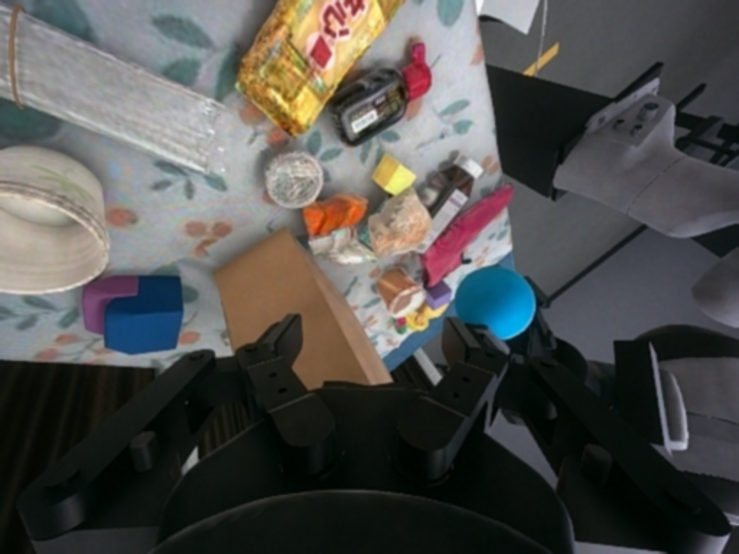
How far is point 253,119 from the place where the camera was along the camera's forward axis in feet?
0.77

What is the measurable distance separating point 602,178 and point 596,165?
0.086ft

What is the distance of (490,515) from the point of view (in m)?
0.05

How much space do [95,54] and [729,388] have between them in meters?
0.56

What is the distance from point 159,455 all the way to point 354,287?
41.7 cm

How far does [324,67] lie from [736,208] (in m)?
0.57

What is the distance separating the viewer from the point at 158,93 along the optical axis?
17.5 cm

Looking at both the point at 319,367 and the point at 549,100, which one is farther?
the point at 549,100

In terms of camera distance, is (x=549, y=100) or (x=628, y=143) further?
(x=549, y=100)

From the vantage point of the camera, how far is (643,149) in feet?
1.46

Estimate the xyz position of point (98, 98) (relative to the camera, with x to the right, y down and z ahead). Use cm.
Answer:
(-16.4, -10.8, 16.0)

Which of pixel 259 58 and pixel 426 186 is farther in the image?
pixel 426 186

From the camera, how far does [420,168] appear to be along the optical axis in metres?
0.37

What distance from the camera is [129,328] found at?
254 mm

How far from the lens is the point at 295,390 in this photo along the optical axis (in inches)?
2.95

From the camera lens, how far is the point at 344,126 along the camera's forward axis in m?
0.25

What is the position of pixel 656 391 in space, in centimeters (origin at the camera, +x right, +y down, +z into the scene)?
(23.8, 9.5, 21.8)
